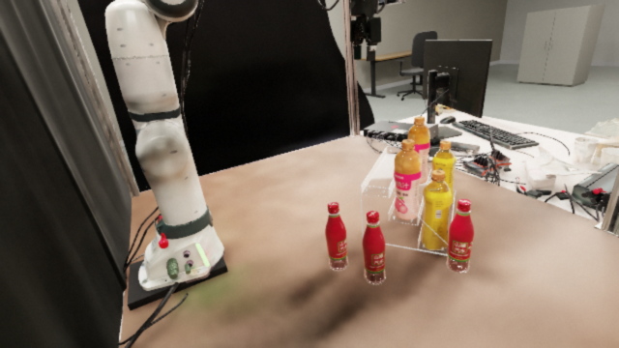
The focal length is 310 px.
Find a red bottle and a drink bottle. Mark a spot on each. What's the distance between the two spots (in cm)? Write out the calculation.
Red bottle: pixel (378, 245), depth ≈ 68.1 cm
Drink bottle: pixel (405, 182), depth ≈ 76.4 cm
Gap across the image ≈ 16.1 cm
Depth gap = 76.4 - 68.1 = 8.3 cm
Total distance = √(gap across the image² + depth gap²) = √(16.1² + 8.3²) = 18.1 cm
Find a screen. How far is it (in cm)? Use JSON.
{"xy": [462, 96], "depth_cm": 148.2}
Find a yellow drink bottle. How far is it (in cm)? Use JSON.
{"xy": [441, 200], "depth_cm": 74.5}
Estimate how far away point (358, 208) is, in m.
1.050
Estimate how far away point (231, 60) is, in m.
1.389
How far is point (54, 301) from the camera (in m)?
0.456
